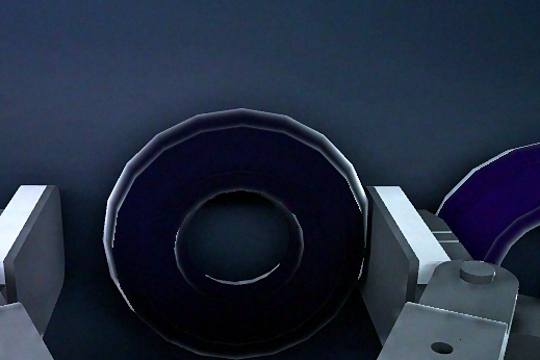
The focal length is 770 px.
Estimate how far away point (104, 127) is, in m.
0.151
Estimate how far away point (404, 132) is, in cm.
15.4
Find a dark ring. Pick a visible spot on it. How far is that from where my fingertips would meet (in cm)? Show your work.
Where the fingertips would meet: at (210, 232), depth ≈ 15.6 cm
Dark ring: at (225, 147), depth ≈ 13.7 cm
Ahead = object depth − fingertip depth = 13.7 − 15.6 = -1.9 cm
Right of the fingertips ≈ 0.3 cm
Down from the fingertips ≈ -1.6 cm
Total distance = √(ahead² + right² + down²) = √((-1.9)² + 0.3² + (-1.6)²) = 2.5 cm
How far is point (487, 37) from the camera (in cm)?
14.8
